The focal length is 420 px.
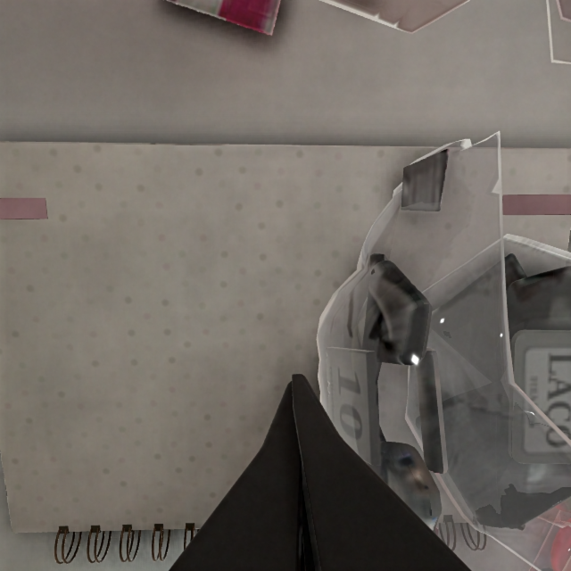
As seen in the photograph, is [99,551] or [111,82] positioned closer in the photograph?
[111,82]

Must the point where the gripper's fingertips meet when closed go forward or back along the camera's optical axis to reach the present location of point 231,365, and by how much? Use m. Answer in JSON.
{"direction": "forward", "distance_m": 0.039}

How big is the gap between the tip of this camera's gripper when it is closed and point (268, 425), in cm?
5.0

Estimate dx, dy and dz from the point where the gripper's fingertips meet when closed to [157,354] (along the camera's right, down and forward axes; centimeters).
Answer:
(-4.9, -0.5, 3.7)

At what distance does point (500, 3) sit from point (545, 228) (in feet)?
0.254

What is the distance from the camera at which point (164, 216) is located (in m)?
0.142

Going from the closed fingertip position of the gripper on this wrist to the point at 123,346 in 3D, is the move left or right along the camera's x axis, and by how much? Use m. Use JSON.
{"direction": "left", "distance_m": 0.061}

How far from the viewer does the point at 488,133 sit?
0.151 meters

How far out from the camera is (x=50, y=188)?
5.44 inches

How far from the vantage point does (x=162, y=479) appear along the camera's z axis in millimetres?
162

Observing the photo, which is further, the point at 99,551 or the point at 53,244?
the point at 99,551

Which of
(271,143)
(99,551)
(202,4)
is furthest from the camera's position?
(99,551)

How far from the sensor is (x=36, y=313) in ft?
0.482

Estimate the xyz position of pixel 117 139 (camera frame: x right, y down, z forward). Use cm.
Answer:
(-5.8, -5.1, 14.7)

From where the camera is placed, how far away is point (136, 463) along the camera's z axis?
16.0 cm

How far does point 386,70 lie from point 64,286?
0.437 feet

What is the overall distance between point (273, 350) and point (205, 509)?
7.1cm

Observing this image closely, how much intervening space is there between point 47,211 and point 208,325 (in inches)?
2.56

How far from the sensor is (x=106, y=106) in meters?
0.144

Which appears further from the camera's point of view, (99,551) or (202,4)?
(99,551)

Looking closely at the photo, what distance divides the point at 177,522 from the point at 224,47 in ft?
0.578

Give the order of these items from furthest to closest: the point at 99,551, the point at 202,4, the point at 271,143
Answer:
the point at 99,551
the point at 271,143
the point at 202,4

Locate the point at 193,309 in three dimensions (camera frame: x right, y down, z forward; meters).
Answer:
(-0.032, 0.008, 0.149)

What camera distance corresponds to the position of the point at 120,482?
16.2 cm

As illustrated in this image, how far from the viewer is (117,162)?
0.137 m

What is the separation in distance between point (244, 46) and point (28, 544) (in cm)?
21.5

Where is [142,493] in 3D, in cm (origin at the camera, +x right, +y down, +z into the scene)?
(-5.5, 8.0, 16.3)
